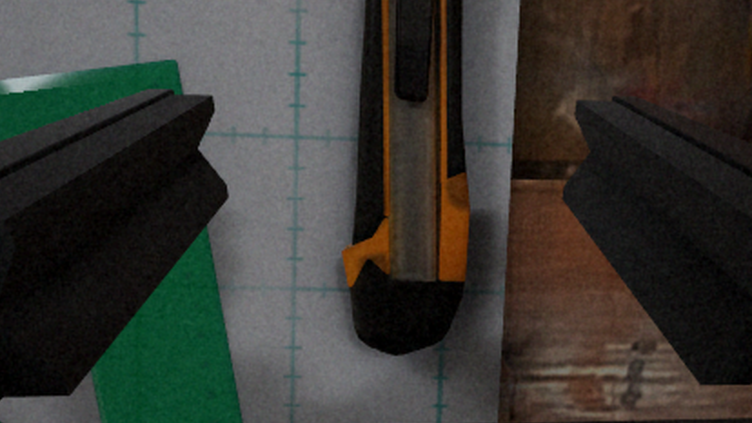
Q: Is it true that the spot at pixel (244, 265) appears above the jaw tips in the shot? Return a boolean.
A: False.
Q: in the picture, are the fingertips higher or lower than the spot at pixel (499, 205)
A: Higher.
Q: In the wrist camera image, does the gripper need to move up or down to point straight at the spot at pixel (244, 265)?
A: Down.
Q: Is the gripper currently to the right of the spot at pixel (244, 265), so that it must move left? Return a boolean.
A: True
